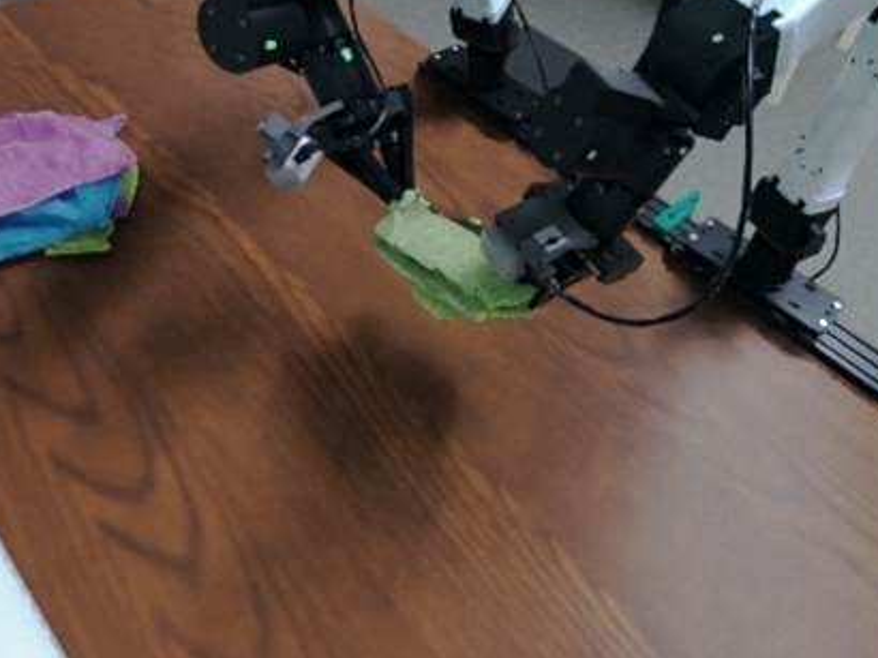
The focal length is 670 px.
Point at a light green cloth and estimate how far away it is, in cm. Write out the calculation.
Pixel: (414, 238)
Endpoints: (398, 201), (494, 316)
Size in pixels = √((494 - 398)² + (316 - 201)²) = 150 px
True size ≈ 14.2 cm
Depth = focal length × true size / size in pixels = 670 × 14.2 / 150 = 63.4 cm
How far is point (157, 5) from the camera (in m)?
1.127
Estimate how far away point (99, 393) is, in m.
0.675
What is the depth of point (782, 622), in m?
0.610
